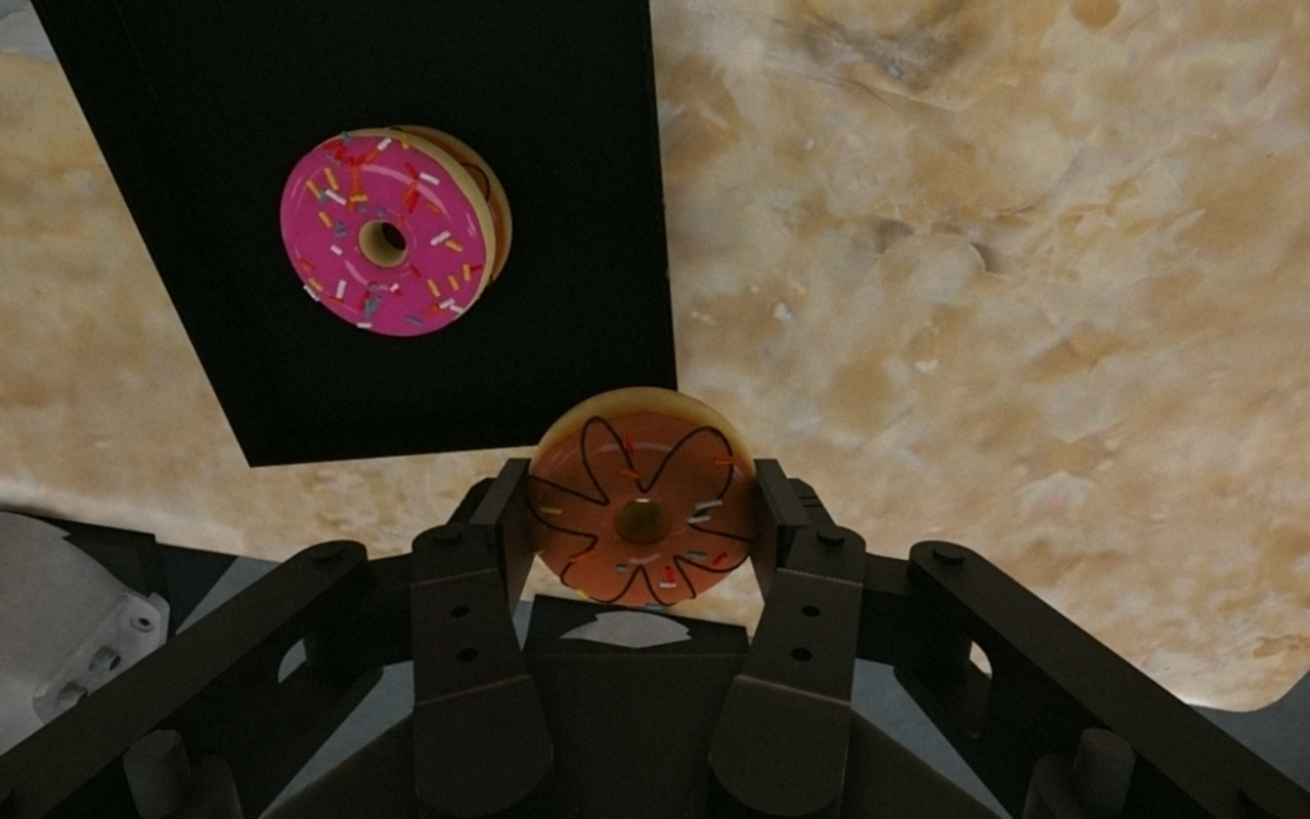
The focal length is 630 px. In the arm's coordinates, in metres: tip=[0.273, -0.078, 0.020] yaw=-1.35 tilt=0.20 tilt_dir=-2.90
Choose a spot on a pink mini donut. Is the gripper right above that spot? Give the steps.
Pink mini donut: pixel (403, 184)
Going straight down, the gripper lands at: (644, 354)
Error right in the picture ≈ -0.060 m
Error up in the picture ≈ 0.066 m
Picture right, in the arm's axes = (cos(yaw), sin(yaw)) = (cos(-1.35), sin(-1.35)) = (0.219, -0.976)
Picture up, in the arm's axes = (-sin(yaw), cos(yaw)) = (0.976, 0.219)
Move = error right · picture right + error up · picture up = -0.060 · (0.219, -0.976) + 0.066 · (0.976, 0.219) = (0.051, 0.073) m
Target = tip + move = (0.273, -0.078) + (0.051, 0.073) = (0.324, -0.005) m
Distance to move = √(0.051² + 0.073²) = 0.089 m
Lined up (within 0.02 m)? 0.089 ≥ 0.02, so no
